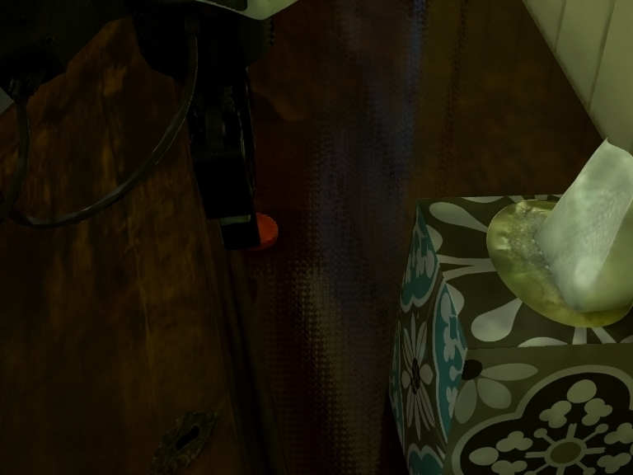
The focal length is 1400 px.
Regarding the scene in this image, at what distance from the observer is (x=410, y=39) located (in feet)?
3.458

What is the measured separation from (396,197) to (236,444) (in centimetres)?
23.3

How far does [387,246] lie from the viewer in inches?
33.73

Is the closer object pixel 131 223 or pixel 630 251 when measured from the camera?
pixel 630 251

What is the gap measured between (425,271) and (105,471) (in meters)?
0.249

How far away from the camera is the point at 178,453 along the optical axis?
757 mm

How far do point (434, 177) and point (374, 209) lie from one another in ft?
0.181

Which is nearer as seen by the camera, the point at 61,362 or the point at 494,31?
the point at 61,362

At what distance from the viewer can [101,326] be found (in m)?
0.884

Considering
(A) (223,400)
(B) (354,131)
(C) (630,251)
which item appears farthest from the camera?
(B) (354,131)

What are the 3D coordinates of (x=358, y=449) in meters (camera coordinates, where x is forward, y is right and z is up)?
(0.724, 0.022, -0.110)

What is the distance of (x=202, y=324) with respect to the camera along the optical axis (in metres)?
0.809

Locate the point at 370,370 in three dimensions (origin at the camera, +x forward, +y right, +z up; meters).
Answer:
(0.771, 0.030, -0.073)

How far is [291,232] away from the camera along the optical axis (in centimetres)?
86.2

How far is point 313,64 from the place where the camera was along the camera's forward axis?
1017 millimetres

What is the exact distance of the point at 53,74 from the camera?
2.262 feet

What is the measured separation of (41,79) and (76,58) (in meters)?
0.462

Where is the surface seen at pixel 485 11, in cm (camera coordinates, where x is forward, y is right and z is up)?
(109.4, 13.2, 17.6)

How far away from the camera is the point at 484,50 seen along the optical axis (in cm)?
104.8

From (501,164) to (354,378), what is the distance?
9.19 inches

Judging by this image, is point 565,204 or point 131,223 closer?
point 565,204

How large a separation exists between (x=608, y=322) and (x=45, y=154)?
577 mm

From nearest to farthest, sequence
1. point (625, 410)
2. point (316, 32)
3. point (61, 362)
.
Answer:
point (625, 410), point (61, 362), point (316, 32)
